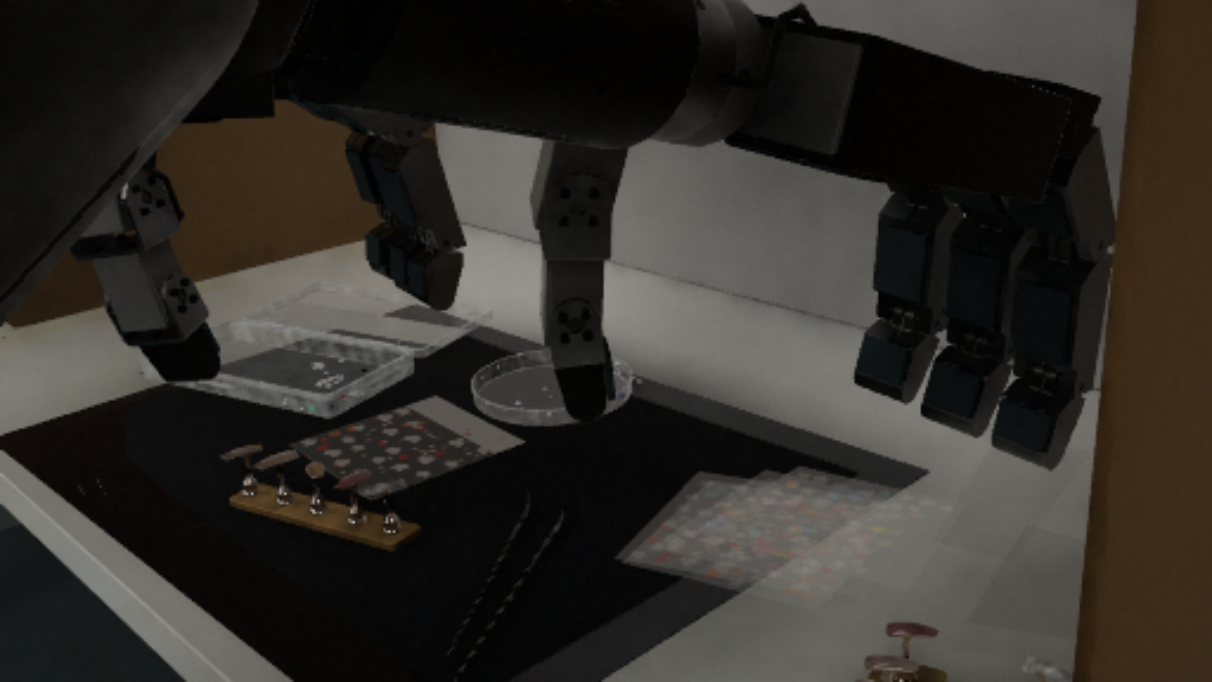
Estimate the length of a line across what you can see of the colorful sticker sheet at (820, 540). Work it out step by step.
Physical span ≈ 13.3 cm
Edge pixels: (665, 505), (925, 564)
Span in the image = √((925 − 665)² + (564 − 505)²) = 267 px
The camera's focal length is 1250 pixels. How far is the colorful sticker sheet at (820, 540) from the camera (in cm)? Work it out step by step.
Distance from the camera = focal length × physical span ÷ span in the image = 1250 × 13.3 ÷ 267 = 62.3 cm
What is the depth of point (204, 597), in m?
0.580
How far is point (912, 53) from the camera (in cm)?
31.8
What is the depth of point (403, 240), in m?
0.683
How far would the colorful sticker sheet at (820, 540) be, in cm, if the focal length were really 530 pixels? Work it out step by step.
Distance from the camera = focal length × physical span ÷ span in the image = 530 × 13.3 ÷ 267 = 26.4 cm
